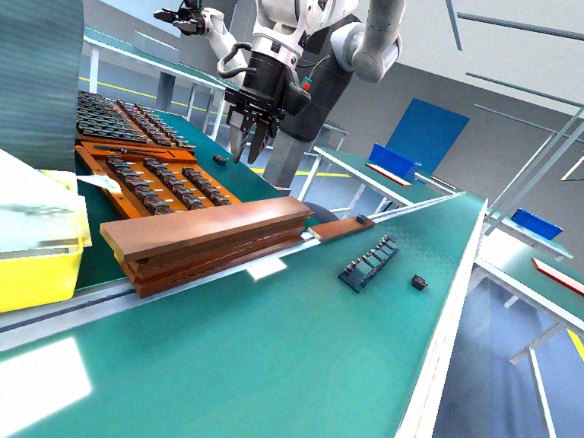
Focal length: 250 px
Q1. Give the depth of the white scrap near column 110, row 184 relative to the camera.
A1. approx. 0.380 meters

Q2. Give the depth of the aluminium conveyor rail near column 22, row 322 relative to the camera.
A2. approx. 0.212 meters

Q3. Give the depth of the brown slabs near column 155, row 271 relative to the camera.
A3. approx. 0.247 meters

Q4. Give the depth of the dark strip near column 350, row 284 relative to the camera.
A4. approx. 0.440 meters

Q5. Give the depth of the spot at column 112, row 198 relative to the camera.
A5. approx. 0.363 meters

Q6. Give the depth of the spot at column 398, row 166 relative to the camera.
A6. approx. 2.147 meters

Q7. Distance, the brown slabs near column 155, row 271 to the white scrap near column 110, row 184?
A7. approx. 0.220 meters

